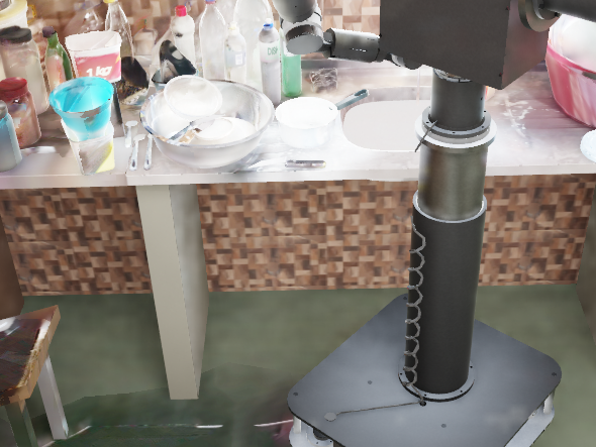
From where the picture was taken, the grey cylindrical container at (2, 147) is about 2.43 m away.
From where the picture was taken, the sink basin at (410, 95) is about 2.79 m away.
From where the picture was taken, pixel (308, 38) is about 2.32 m away.
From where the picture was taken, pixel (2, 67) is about 2.64 m away.
